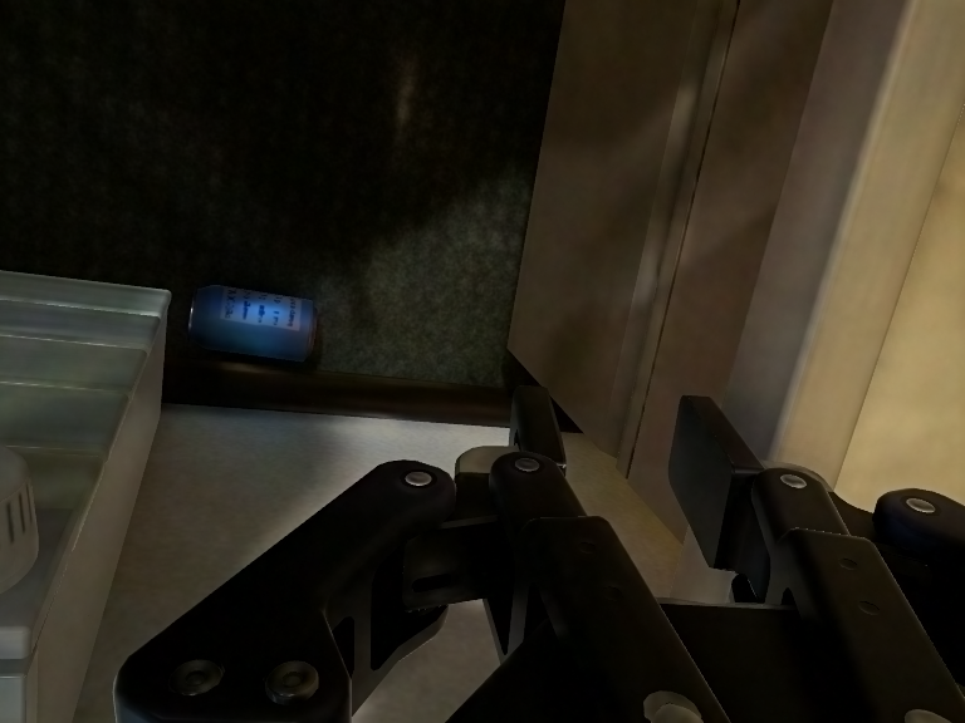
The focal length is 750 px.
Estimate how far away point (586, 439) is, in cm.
83.6
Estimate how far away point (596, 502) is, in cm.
69.4
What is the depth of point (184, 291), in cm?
78.5
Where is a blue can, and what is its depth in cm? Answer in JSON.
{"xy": [255, 329], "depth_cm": 75.1}
